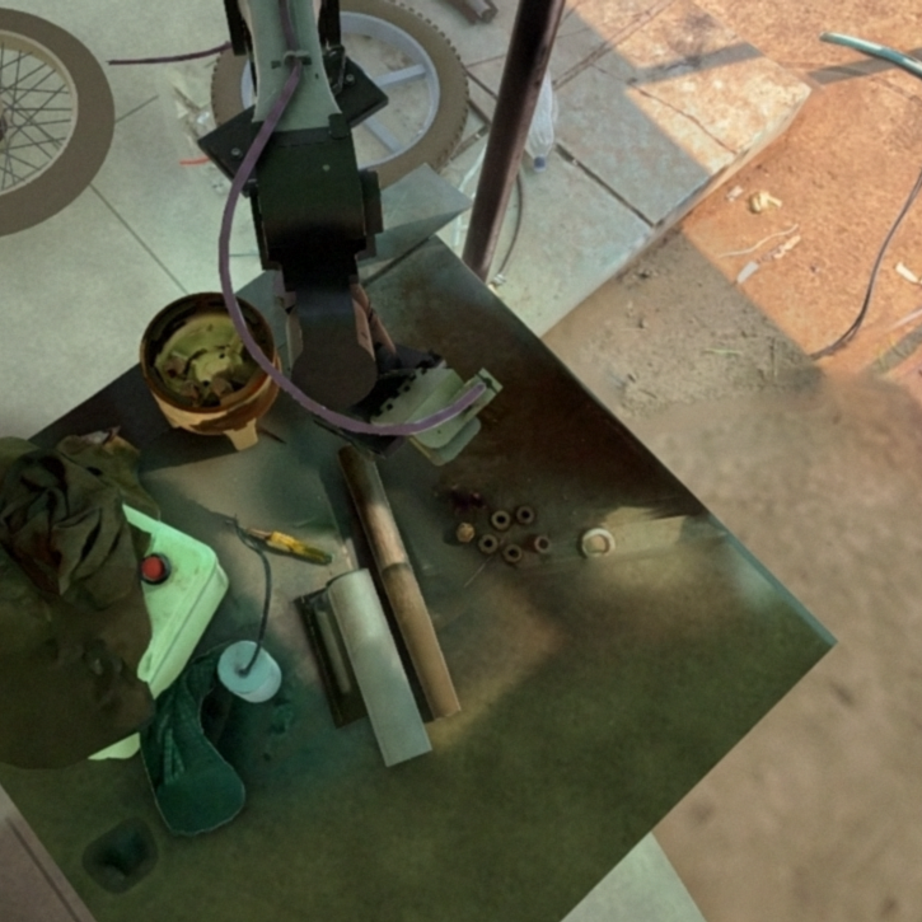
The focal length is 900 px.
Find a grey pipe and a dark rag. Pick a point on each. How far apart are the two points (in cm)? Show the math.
Grey pipe: pixel (349, 594), depth ≈ 90.1 cm
Dark rag: pixel (71, 694), depth ≈ 79.6 cm
Offset in the image plane ≈ 25.0 cm
Depth offset = 90.1 - 79.6 = 10.5 cm
Distance = sqrt(offset in the image plane^2 + depth offset^2) = sqrt(25.0^2 + 10.5^2) = 27.1 cm
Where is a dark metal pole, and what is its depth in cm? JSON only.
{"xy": [509, 121], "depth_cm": 91.7}
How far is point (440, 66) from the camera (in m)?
2.14
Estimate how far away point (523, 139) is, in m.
0.95
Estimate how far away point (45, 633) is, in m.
0.80
